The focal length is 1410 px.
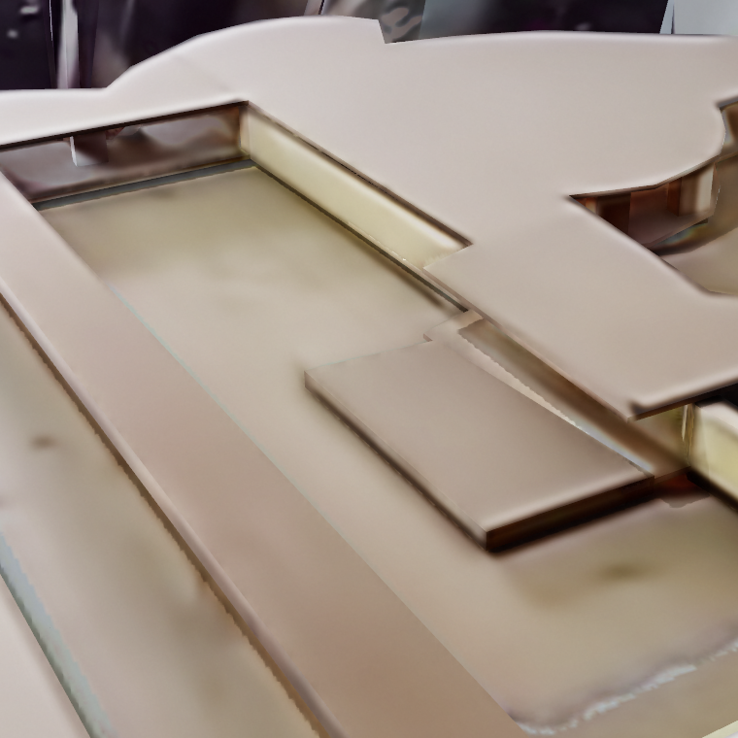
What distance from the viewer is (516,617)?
73.3cm

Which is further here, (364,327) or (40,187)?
(40,187)

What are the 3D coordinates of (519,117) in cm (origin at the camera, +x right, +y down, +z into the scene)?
(13.2, -22.0, 123.6)

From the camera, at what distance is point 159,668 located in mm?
705

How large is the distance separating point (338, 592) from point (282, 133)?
660 millimetres

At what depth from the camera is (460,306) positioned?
1.05 metres

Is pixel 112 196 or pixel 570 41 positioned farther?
pixel 570 41

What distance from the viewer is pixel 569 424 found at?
0.87 metres

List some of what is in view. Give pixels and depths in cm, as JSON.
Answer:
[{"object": "small brown board", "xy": [426, 412], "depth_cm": 89.2}]

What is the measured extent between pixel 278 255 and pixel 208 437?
0.38 metres

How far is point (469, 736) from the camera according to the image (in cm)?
57.6

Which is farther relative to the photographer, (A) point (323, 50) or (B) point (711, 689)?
(A) point (323, 50)

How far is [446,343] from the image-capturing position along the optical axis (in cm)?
97.7

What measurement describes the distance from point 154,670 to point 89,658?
36 millimetres

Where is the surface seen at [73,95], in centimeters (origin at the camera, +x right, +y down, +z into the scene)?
(-27.6, -25.5, 131.6)

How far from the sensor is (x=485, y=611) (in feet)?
2.42

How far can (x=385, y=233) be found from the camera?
44.05 inches

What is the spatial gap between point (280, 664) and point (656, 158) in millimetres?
651
